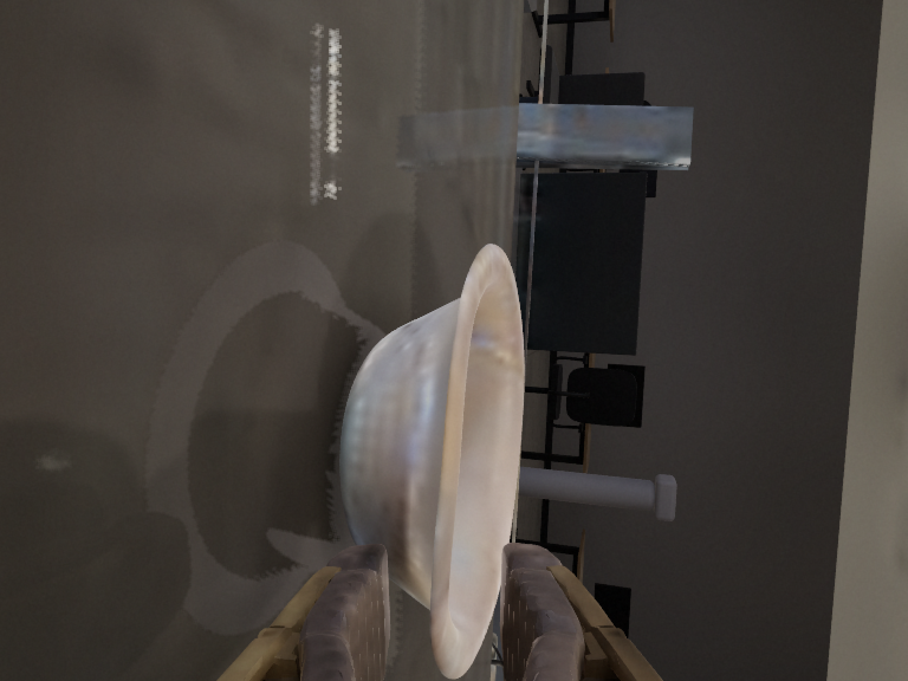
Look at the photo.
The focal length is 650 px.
Projected onto the approach axis, the distance from the fingertips to the bowl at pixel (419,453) comes to 2.3 cm.
The jaws are nearer to one of pixel (478,647) and pixel (425,595), namely pixel (425,595).
For a straight-on approach to the bowl, shift the end effector 0.8 cm to the left and 2.5 cm up.
The distance from the fingertips to pixel (469,333) is 6.7 cm.
